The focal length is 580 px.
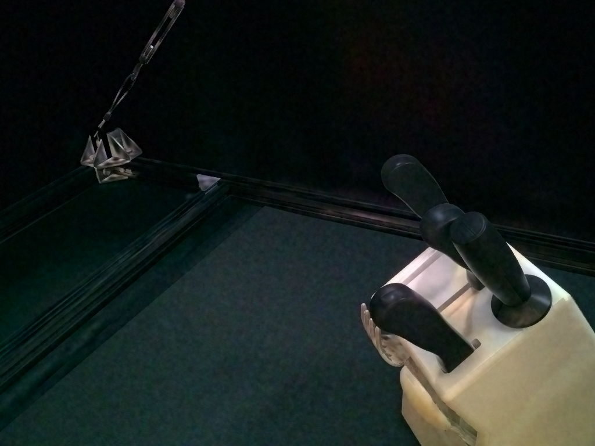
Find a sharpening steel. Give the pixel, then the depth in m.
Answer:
[487, 263], 0.202 m

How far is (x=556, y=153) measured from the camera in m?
0.433

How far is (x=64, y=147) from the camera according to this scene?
623 mm

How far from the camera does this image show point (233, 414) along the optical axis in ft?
1.163

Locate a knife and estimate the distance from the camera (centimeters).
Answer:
(403, 310), 20.3 centimeters

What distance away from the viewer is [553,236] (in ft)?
1.503

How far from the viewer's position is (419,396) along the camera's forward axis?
0.770 ft

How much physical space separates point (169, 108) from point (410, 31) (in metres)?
0.272

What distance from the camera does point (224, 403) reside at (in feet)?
1.188

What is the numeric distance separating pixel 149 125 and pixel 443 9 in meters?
0.341

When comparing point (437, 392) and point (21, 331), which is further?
point (21, 331)

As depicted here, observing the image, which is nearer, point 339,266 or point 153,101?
point 339,266

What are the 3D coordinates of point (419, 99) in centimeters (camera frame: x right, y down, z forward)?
(9.8, -10.0, 46.3)

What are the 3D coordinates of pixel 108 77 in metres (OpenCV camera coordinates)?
(-0.202, -0.156, 0.618)

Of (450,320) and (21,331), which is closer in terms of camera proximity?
(450,320)

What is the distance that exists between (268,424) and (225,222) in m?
0.245

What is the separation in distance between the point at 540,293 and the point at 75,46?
0.519 meters

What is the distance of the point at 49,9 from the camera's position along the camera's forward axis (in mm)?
572

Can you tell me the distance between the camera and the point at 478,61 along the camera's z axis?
42.7 centimetres
